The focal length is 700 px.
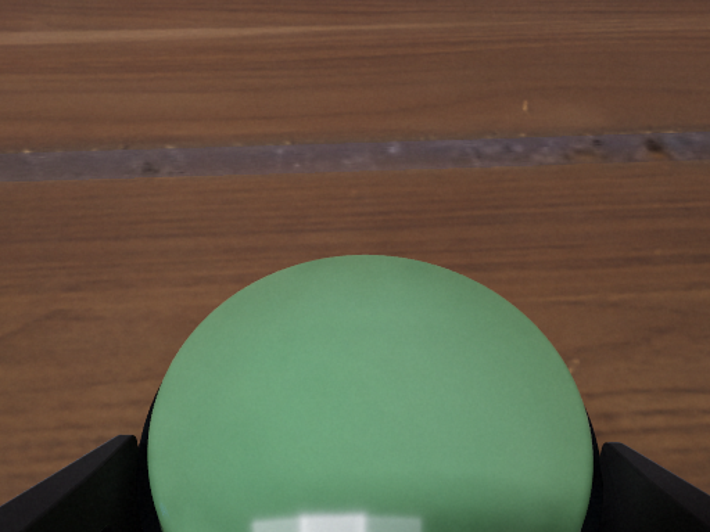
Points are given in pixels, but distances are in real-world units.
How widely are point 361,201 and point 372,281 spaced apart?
0.138 meters

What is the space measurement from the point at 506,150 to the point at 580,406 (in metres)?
0.181

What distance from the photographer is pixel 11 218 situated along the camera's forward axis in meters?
0.252

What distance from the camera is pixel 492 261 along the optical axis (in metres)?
0.238

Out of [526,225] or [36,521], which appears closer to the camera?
[36,521]

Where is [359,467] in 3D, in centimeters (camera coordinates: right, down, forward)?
(0.1, 2.8, 9.7)

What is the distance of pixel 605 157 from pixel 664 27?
0.369ft

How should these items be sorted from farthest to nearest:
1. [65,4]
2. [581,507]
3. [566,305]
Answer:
[65,4] > [566,305] > [581,507]

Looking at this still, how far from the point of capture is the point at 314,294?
4.74 inches

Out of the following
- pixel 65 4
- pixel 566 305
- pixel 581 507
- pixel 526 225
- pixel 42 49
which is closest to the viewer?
pixel 581 507

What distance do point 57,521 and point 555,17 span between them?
0.335m

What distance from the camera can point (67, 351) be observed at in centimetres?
21.2

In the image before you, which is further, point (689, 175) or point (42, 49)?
point (42, 49)

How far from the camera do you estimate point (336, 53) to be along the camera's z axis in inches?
12.87

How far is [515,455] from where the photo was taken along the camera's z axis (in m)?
0.101

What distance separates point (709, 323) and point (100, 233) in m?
0.206

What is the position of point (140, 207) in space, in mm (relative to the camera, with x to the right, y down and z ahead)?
(-79, -22, 256)

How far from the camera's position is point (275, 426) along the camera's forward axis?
0.101 m

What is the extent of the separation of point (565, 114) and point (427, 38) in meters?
0.082

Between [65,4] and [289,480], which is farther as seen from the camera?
[65,4]

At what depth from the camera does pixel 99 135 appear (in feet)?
0.935

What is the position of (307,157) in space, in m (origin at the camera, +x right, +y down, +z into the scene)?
(-0.019, -0.043, 0.275)

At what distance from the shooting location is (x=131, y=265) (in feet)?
0.775
